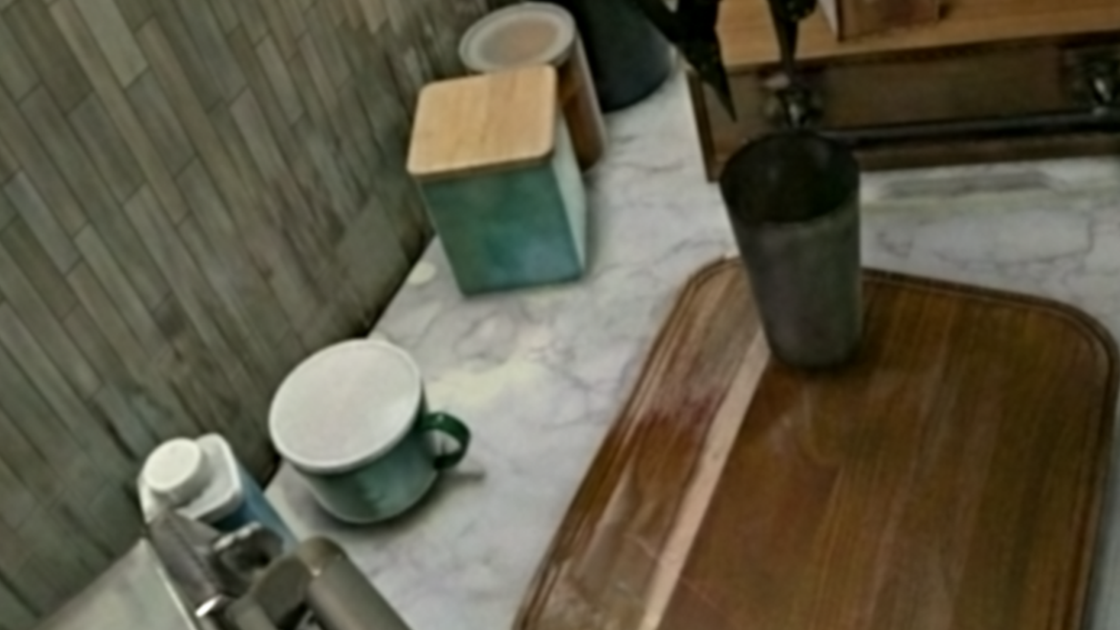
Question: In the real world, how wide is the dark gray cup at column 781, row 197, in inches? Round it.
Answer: 3

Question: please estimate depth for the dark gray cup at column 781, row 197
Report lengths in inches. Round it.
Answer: 33

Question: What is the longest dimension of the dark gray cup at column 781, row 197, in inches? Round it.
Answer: 7

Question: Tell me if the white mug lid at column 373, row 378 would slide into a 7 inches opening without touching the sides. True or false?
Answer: true

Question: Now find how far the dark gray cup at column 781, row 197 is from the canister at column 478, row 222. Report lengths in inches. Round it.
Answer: 10

